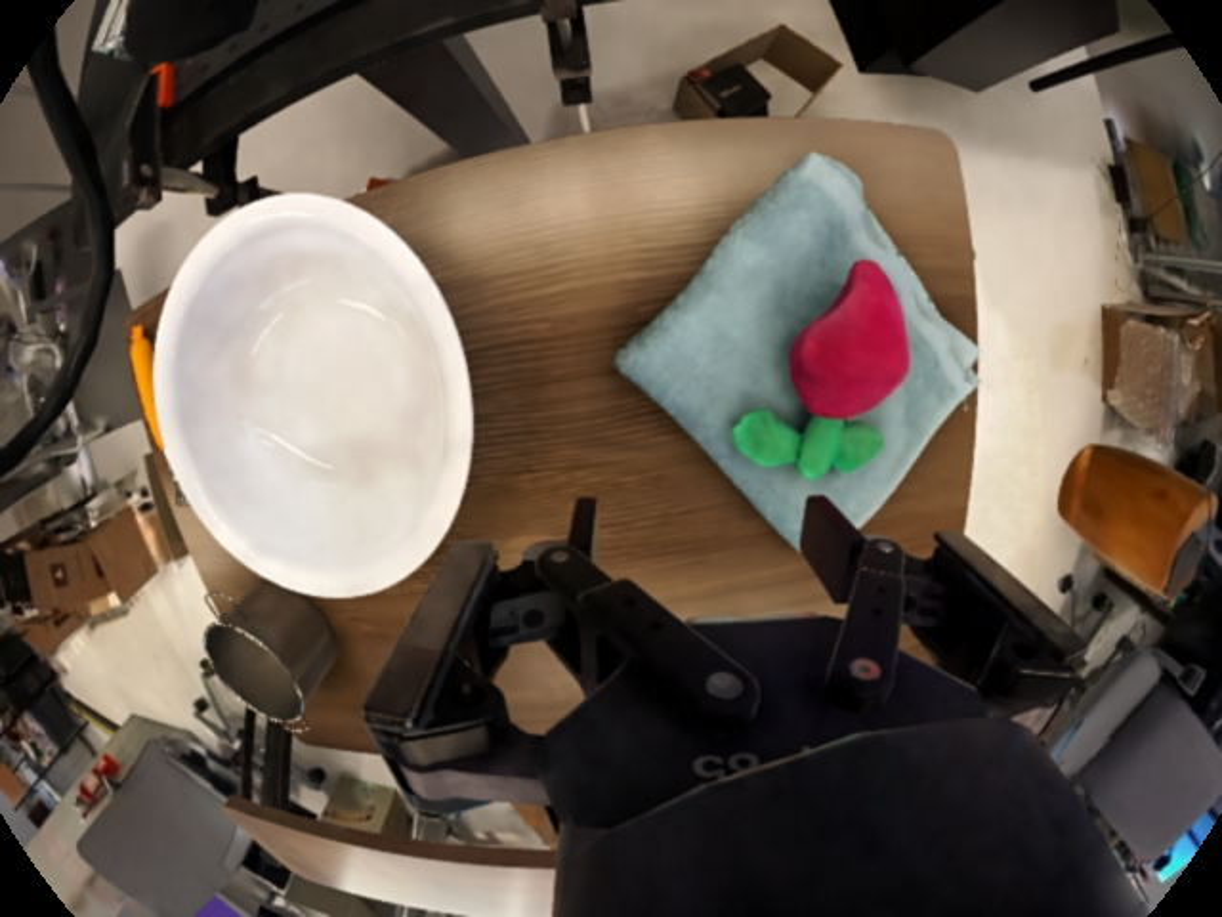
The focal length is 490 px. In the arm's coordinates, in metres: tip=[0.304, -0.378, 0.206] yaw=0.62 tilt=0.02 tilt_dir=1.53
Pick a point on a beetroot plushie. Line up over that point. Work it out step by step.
Beetroot plushie: pixel (846, 379)
Where the gripper would land: (668, 432)
Offset right in the picture ≈ 0.072 m
Offset up in the picture ≈ 0.043 m
Picture right, in the arm's axes = (cos(yaw), sin(yaw)) = (cos(0.62), sin(0.62)) = (0.814, 0.581)
Picture up, in the arm's axes = (-sin(yaw), cos(yaw)) = (-0.581, 0.814)
Move = offset right * picture right + offset up * picture up = 0.072 * (0.814, 0.581) + 0.043 * (-0.581, 0.814) = (0.034, 0.077) m
Goal = tip + move = (0.304, -0.378) + (0.034, 0.077) = (0.338, -0.301) m
Distance to move = sqrt(0.034^2 + 0.077^2) = 0.084 m
Already lined up (within 0.02 m)? 0.084 >= 0.02, so no
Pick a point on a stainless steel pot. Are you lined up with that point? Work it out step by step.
Stainless steel pot: pixel (260, 650)
Where the gripper would land: (668, 432)
Offset right in the picture ≈ -0.334 m
Offset up in the picture ≈ -0.182 m
Picture right, in the arm's axes = (cos(yaw), sin(yaw)) = (cos(0.62), sin(0.62)) = (0.814, 0.581)
Picture up, in the arm's axes = (-sin(yaw), cos(yaw)) = (-0.581, 0.814)
Move = offset right * picture right + offset up * picture up = -0.334 * (0.814, 0.581) + (-0.182) * (-0.581, 0.814) = (-0.166, -0.342) m
Goal = tip + move = (0.304, -0.378) + (-0.166, -0.342) = (0.138, -0.720) m
Distance to move = sqrt((-0.166)^2 + (-0.342)^2) = 0.380 m
Lined up (within 0.02 m)? 0.380 >= 0.02, so no
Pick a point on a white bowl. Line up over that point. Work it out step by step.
White bowl: pixel (340, 442)
Where the gripper would land: (668, 432)
Offset right in the picture ≈ -0.200 m
Offset up in the picture ≈ -0.002 m
Picture right, in the arm's axes = (cos(yaw), sin(yaw)) = (cos(0.62), sin(0.62)) = (0.814, 0.581)
Picture up, in the arm's axes = (-sin(yaw), cos(yaw)) = (-0.581, 0.814)
Move = offset right * picture right + offset up * picture up = -0.200 * (0.814, 0.581) + (-0.002) * (-0.581, 0.814) = (-0.162, -0.118) m
Goal = tip + move = (0.304, -0.378) + (-0.162, -0.118) = (0.142, -0.496) m
Distance to move = sqrt((-0.162)^2 + (-0.118)^2) = 0.200 m
Already lined up (within 0.02 m)? 0.200 >= 0.02, so no
